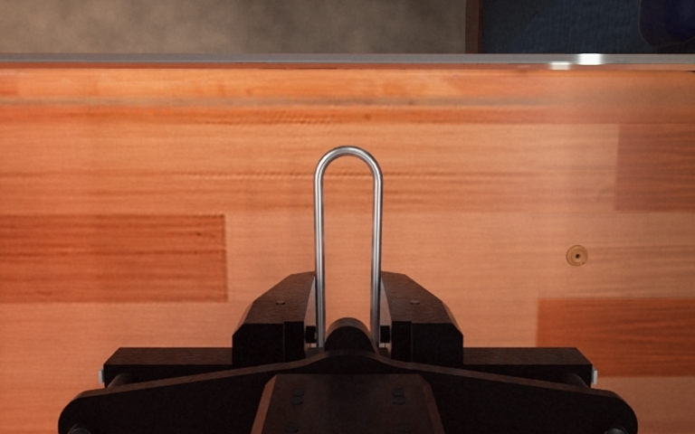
Q: the depth at point x=101, y=9 (cm)?
A: 66.1
Q: Find which of point x=234, y=30 and point x=376, y=391 lies farther from the camera.
A: point x=234, y=30
Q: camera to point x=431, y=355 distance pls
In cm, please.
A: 12.8
Q: What is the distance between point x=101, y=9 and point x=317, y=181, measured point to point (cm)?
A: 58.5
Q: Distance of point x=50, y=48 from the lens (cm)?
A: 66.5
